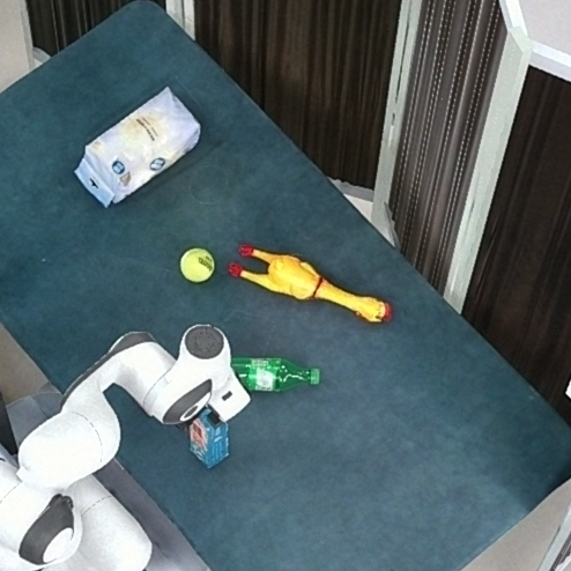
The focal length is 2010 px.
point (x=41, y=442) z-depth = 3.19 metres
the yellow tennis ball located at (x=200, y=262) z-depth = 4.05 metres
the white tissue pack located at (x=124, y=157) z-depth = 4.13 metres
